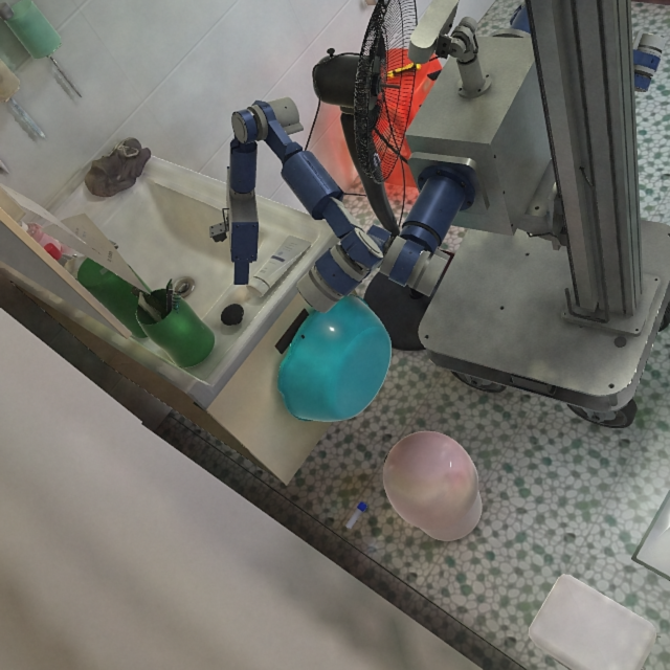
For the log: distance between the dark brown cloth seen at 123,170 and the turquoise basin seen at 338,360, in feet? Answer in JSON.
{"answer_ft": 2.7}
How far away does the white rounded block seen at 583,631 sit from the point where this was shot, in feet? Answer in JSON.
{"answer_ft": 4.0}
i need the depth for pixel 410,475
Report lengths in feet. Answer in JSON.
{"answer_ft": 6.1}
